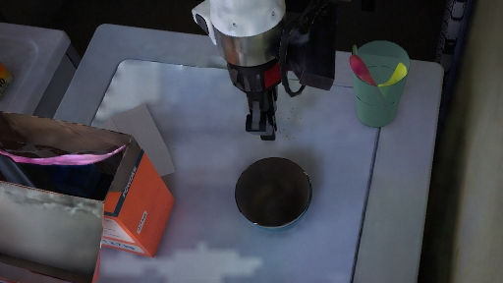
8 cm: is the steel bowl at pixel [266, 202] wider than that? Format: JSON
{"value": true}

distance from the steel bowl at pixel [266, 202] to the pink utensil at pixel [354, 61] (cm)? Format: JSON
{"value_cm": 26.1}

